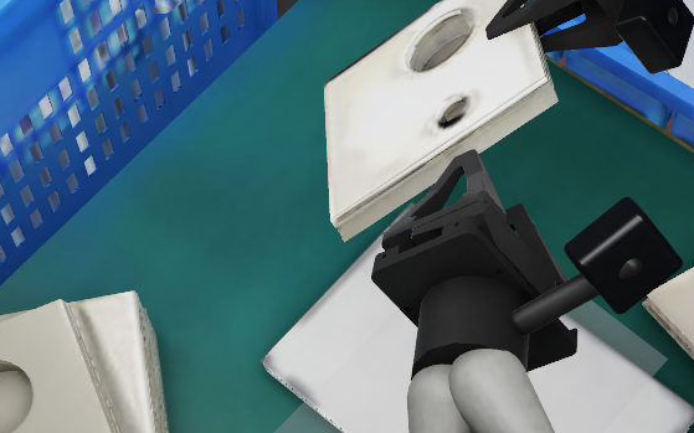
Which is nearer to the camera, would you say: point (646, 56) or the blue slotted basket at (11, 52)?
Point (646, 56).

Please give distance of point (126, 299) from the blue slotted basket at (11, 52). (in cm)
~25.4 cm.

I'm trying to figure out if point (309, 102) or point (368, 176) is closer to the camera. Which?
Point (368, 176).

Please report the distance between the lens and point (314, 114). (in cm)
~116.4 cm.

